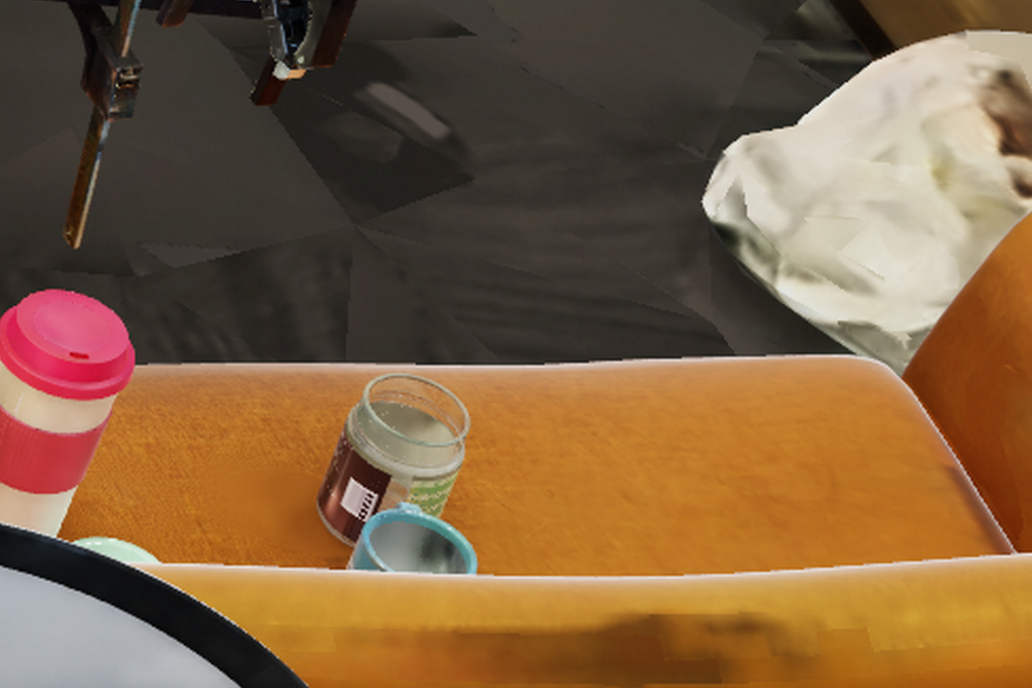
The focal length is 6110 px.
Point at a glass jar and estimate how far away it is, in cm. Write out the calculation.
Location: (418, 421)
Edges: (337, 442), (451, 487)
Apparent size = √((451 − 337)² + (487 − 442)²) = 123 px
Real size ≈ 8.6 cm
Distance from the camera = focal length × real size ÷ apparent size = 6110 × 8.6 ÷ 123 = 427.2 cm
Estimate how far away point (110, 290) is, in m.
5.307
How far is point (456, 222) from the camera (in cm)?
555.7
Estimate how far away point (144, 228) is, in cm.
540.1
